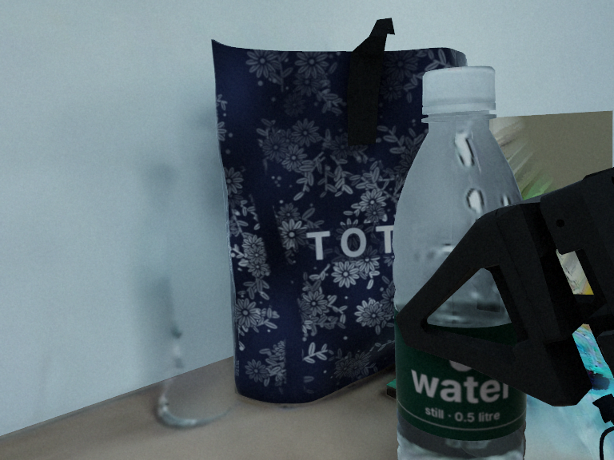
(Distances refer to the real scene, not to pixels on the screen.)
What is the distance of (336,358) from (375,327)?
40 mm

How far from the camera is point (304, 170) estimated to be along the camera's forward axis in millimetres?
384

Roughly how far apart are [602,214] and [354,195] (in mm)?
242

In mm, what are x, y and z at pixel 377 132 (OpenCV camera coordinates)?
(50, -70, 374)

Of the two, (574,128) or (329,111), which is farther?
(574,128)

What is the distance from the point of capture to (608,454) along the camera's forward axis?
1.022ft

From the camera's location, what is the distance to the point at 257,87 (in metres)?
0.37

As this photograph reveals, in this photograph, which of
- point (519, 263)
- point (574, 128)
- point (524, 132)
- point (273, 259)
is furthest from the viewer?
point (574, 128)

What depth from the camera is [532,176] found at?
20.66 inches

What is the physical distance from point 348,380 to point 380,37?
10.75 inches

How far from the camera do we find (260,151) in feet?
1.24

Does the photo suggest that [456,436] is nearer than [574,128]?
Yes

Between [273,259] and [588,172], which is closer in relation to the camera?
[273,259]

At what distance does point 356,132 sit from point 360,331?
153mm

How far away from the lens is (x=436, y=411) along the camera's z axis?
0.761 ft

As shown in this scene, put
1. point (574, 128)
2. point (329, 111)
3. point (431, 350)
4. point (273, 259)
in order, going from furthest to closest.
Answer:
point (574, 128) > point (273, 259) > point (329, 111) > point (431, 350)

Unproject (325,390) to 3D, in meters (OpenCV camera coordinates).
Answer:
(0.015, 0.131, 0.427)

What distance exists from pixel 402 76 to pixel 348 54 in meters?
0.04

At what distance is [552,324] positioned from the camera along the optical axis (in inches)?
6.53

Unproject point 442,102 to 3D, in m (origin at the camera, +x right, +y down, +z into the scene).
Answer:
(0.057, -0.054, 0.221)

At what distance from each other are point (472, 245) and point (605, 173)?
48 mm

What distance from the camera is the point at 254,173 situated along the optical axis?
0.39 meters

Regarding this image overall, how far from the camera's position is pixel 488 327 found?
0.22 meters
